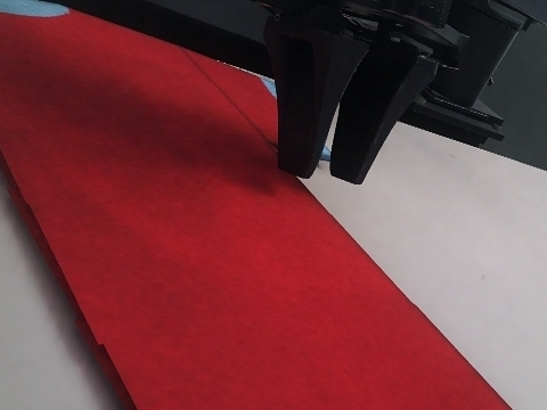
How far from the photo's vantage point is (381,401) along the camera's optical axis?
0.25 m

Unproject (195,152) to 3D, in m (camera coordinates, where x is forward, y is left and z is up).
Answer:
(0.355, 0.038, 0.026)

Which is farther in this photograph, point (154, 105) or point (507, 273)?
point (507, 273)

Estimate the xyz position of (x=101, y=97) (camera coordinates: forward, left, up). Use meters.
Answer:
(0.359, 0.085, 0.053)

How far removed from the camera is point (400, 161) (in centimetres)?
53.4

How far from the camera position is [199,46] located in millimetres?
713

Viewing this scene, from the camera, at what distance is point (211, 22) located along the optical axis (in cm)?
66.7

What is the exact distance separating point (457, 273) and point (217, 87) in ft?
0.61

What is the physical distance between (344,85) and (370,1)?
0.132ft

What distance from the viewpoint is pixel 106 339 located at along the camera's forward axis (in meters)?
0.22

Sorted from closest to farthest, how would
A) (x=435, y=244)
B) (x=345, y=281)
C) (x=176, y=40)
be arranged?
(x=345, y=281) < (x=435, y=244) < (x=176, y=40)

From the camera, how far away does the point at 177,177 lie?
32.4 cm

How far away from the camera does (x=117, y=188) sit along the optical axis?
29.2 centimetres

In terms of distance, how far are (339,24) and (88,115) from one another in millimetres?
125

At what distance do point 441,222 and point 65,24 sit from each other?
0.26 meters

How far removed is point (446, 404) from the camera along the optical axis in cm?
26.7

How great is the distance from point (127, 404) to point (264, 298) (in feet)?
0.26

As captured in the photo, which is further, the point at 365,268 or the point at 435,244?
the point at 435,244

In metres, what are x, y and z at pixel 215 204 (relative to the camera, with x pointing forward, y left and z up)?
(0.319, 0.025, 0.000)

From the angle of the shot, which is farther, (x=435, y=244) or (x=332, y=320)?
(x=435, y=244)

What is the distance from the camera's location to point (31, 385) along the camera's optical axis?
201mm

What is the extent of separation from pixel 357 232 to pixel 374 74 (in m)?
0.09

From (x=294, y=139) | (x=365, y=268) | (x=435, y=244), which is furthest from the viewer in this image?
(x=435, y=244)
